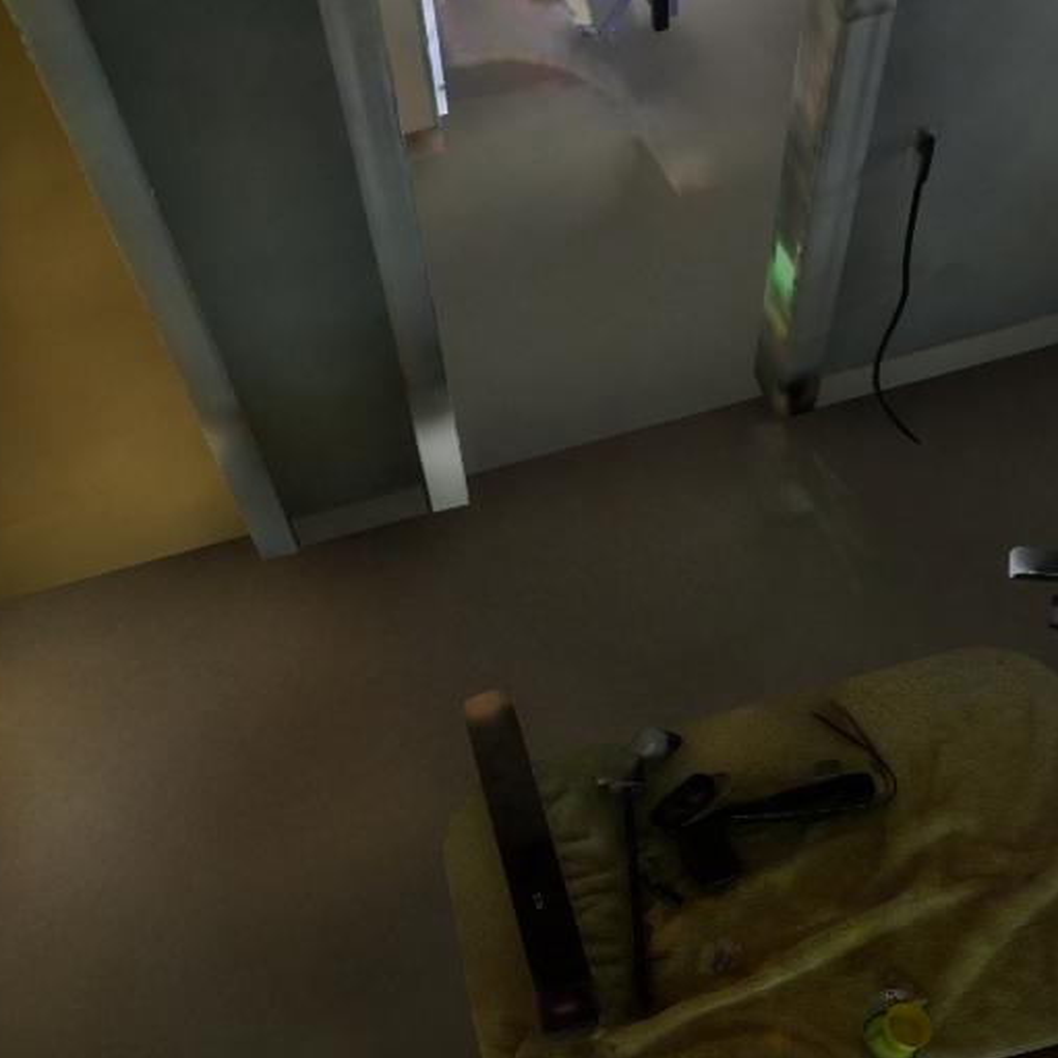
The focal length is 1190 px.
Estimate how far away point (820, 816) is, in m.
1.80
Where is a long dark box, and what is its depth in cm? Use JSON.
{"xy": [582, 1011], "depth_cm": 163.1}
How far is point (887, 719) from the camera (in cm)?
186.4
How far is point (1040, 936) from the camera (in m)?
1.68
